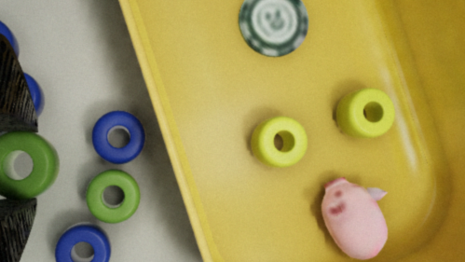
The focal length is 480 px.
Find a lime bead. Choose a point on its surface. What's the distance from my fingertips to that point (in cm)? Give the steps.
Where the fingertips would meet: pixel (27, 165), depth ~ 20.0 cm
Lime bead: pixel (382, 116), depth ~ 26.1 cm
Forward = object depth - fingertip depth = 26.1 - 20.0 = 6.1 cm
Right of the fingertips ~ 17.3 cm
Down from the fingertips ~ -2.4 cm
Distance = sqrt(forward**2 + right**2 + down**2) = sqrt(6.1**2 + 17.3**2 + (-2.4)**2) = 18.5 cm
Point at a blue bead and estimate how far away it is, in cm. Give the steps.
Position in the image: (81, 234)
Edges: (54, 251), (111, 251)
Apparent size = 111 - 54 = 57 px
True size ~ 2.8 cm
Depth = focal length * true size / apparent size = 480 * 2.8 / 57 = 23.6 cm
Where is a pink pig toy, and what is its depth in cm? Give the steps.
Position in the image: (352, 210)
Edges: (354, 183), (354, 258)
Apparent size = 258 - 183 = 75 px
True size ~ 4.0 cm
Depth = focal length * true size / apparent size = 480 * 4.0 / 75 = 25.6 cm
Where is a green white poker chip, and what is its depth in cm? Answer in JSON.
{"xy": [276, 9], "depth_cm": 27.1}
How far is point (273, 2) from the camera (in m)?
0.271
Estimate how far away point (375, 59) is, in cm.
28.2
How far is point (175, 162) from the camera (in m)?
0.204
